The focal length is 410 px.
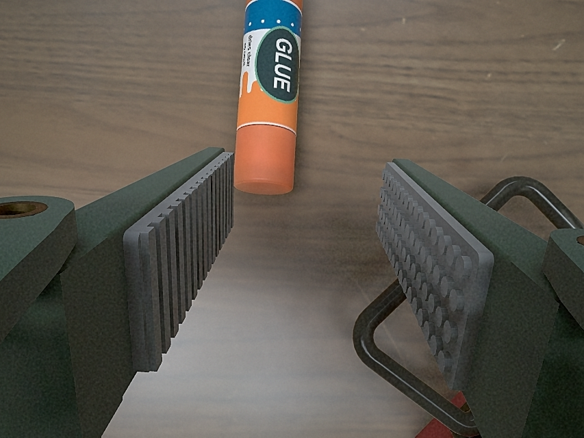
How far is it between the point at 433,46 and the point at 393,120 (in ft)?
0.15

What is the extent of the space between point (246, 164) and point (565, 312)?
150mm

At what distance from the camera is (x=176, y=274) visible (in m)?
0.07

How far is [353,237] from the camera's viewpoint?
0.20m

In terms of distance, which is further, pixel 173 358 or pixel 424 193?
pixel 173 358

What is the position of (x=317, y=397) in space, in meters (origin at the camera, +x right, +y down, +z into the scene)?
(0.012, 0.082, 0.189)

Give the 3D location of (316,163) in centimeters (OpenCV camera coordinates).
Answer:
(1.2, -2.7, 20.5)

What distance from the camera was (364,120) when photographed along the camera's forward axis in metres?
0.21

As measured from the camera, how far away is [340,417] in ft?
0.62

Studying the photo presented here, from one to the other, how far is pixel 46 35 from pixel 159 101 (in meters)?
0.07

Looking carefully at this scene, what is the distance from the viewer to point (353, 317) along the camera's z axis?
195 millimetres

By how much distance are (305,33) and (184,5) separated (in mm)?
64

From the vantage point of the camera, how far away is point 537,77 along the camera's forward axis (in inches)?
8.39

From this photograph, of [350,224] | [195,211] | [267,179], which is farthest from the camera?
[350,224]

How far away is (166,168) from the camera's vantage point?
8.8cm

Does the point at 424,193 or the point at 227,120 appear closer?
the point at 424,193

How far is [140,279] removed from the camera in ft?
0.18
